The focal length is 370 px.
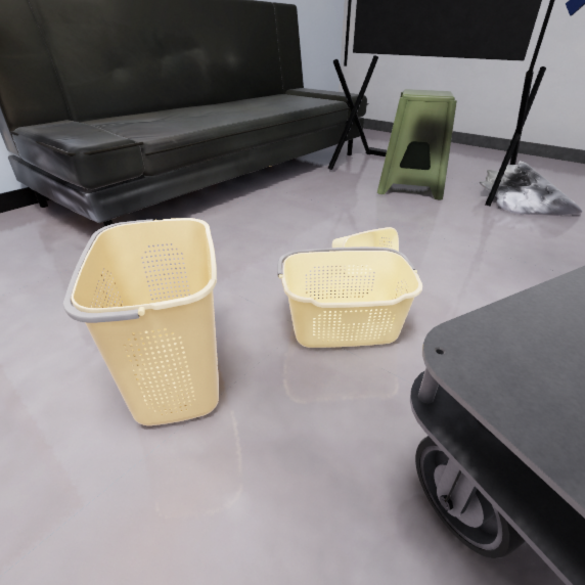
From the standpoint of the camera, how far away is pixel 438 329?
0.470m

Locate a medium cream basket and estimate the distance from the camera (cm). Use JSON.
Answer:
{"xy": [331, 320], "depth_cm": 89.7}

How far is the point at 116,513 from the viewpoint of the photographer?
643mm

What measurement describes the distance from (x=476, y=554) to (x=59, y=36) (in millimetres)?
2044

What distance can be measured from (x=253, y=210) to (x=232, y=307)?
744 millimetres

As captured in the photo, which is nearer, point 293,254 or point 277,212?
point 293,254

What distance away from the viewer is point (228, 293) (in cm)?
117.9

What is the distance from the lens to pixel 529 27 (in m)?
1.414

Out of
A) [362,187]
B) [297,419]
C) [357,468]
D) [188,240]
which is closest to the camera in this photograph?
[357,468]

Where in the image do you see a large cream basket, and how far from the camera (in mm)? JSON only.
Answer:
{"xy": [156, 354], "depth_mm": 649}

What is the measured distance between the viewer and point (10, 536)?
2.023ft

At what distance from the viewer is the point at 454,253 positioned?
55.01 inches

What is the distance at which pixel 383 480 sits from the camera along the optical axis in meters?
0.685

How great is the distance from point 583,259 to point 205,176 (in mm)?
1512

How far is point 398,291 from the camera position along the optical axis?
102.0cm

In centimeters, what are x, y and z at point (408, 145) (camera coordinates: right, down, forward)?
(55.7, -70.4, 177.4)

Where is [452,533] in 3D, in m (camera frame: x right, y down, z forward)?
(0.263, 0.395, 0.611)

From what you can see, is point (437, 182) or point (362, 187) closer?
point (437, 182)

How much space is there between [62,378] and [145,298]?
0.261 meters

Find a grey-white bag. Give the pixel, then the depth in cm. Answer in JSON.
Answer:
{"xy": [537, 195], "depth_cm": 169.0}

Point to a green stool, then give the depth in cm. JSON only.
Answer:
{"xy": [423, 145], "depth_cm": 175.6}
